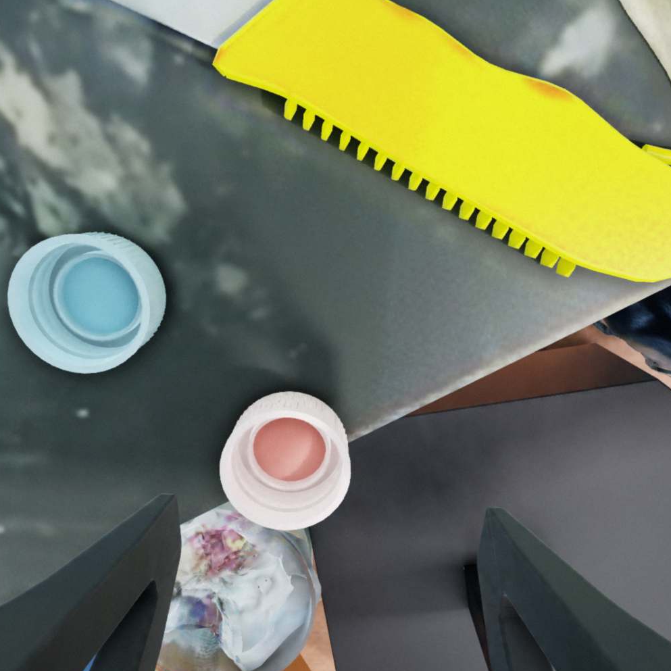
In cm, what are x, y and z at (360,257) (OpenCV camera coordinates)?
(0.6, -1.9, 14.3)

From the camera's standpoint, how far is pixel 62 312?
0.460 ft

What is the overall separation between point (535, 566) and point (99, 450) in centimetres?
11.8

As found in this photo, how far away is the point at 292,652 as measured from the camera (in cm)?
82.8

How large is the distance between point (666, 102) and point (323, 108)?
81mm

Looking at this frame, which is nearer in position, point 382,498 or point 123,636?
point 123,636

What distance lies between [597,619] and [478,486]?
856mm

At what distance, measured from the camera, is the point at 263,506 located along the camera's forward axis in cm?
14.7

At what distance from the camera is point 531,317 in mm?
147

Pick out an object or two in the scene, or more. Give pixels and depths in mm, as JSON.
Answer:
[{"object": "yellow handled utility knife", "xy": [453, 105], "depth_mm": 123}, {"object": "small light-blue round container", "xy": [110, 282], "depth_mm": 141}]

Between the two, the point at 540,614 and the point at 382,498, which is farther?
the point at 382,498

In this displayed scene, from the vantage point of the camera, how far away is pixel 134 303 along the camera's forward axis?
142 millimetres

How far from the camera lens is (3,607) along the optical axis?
0.067m

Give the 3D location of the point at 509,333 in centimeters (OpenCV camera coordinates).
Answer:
(4.4, -0.1, 14.8)

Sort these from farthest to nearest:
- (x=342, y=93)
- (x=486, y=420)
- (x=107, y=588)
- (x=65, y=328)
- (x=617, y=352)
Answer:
(x=617, y=352), (x=486, y=420), (x=65, y=328), (x=342, y=93), (x=107, y=588)

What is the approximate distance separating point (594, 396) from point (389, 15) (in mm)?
831

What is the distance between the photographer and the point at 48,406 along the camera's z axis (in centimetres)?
15.3

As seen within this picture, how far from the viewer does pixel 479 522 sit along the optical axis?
895mm
